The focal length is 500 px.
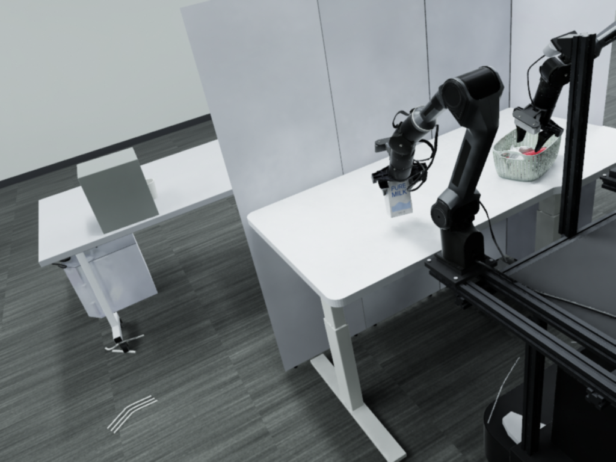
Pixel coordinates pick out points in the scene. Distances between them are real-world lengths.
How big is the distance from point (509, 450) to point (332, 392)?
2.317ft

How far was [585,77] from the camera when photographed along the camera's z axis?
1040mm

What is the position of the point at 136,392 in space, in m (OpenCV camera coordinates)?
(-0.724, 0.683, 2.096)

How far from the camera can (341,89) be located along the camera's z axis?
5.411ft

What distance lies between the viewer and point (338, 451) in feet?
5.504

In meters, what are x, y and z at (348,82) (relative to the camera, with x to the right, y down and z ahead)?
(0.133, -0.495, 1.648)

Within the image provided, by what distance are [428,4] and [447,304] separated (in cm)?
122.7

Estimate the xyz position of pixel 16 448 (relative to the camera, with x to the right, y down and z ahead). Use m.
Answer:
(-1.152, 0.860, 1.959)

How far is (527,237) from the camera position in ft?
7.325

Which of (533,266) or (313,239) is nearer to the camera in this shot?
(533,266)

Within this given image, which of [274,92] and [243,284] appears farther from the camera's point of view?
[243,284]

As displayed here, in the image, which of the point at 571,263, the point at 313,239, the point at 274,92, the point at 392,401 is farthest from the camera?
the point at 392,401

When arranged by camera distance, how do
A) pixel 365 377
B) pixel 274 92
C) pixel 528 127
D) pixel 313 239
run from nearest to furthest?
1. pixel 528 127
2. pixel 313 239
3. pixel 274 92
4. pixel 365 377

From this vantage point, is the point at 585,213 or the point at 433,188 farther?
the point at 585,213

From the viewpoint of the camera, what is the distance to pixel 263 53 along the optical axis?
4.862 feet

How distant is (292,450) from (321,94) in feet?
3.984

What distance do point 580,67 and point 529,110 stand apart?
0.278 meters

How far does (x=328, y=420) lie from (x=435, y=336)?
0.575m

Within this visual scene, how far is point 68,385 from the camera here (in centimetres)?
221.3

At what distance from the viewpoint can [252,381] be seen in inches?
79.68

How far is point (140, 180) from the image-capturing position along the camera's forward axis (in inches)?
67.39

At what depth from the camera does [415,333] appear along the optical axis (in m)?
2.080

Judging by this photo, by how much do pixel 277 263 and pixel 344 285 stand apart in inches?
23.78
